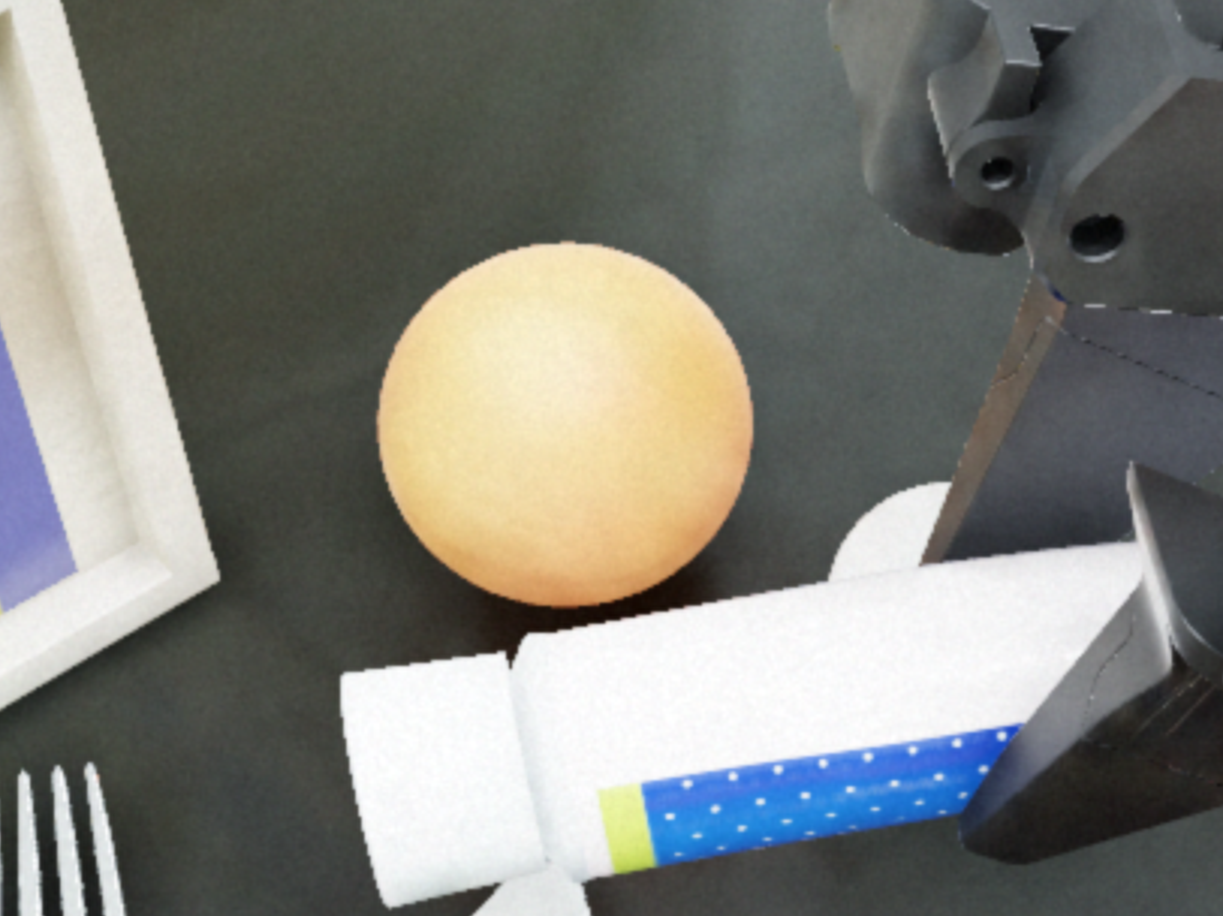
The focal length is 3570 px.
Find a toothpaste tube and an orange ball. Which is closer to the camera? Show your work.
Toothpaste tube: at (652, 778), depth ≈ 45.1 cm
Orange ball: at (640, 399), depth ≈ 57.7 cm
Depths: 45.1 < 57.7
Closer: toothpaste tube
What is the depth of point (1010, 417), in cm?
47.0
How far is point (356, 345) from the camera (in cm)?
66.3
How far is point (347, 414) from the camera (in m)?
0.651
